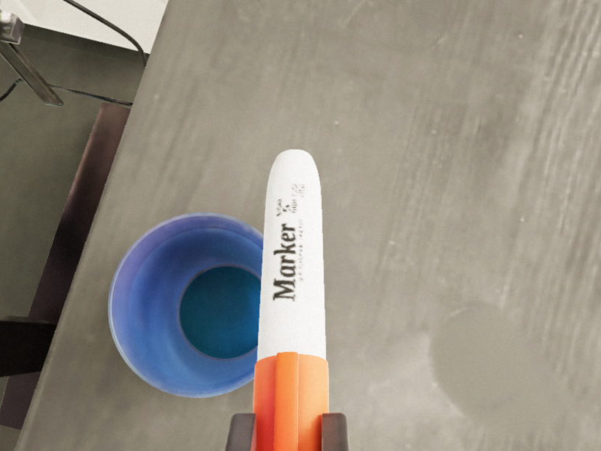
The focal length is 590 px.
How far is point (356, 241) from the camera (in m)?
0.33
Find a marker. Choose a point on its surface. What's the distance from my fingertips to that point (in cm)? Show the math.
Where the fingertips would meet: at (290, 443), depth ~ 16.9 cm
Marker: at (286, 267), depth ~ 19.2 cm
Ahead = object depth - fingertip depth = 19.2 - 16.9 = 2.3 cm
Right of the fingertips ~ -0.2 cm
Down from the fingertips ~ -5.0 cm
Total distance = sqrt(ahead**2 + right**2 + down**2) = sqrt(2.3**2 + (-0.2)**2 + (-5.0)**2) = 5.5 cm
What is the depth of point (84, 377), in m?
0.31
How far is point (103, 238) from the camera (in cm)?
32.3
